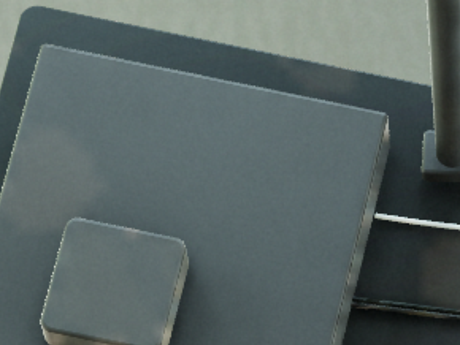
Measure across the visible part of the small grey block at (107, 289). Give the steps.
True size ≈ 12.4 cm
Opposite edges: (52, 276), (177, 307)
Apparent size = √((177 − 52)² + (307 − 276)²) = 129 px
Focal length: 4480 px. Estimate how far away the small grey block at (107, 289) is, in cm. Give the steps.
Depth = focal length × true size ÷ apparent size = 4480 × 12.4 ÷ 129 = 430.6 cm
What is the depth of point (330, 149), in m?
4.434
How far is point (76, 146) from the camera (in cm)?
443.0
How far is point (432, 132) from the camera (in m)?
4.511
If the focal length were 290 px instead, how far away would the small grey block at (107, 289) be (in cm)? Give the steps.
Depth = focal length × true size ÷ apparent size = 290 × 12.4 ÷ 129 = 27.9 cm
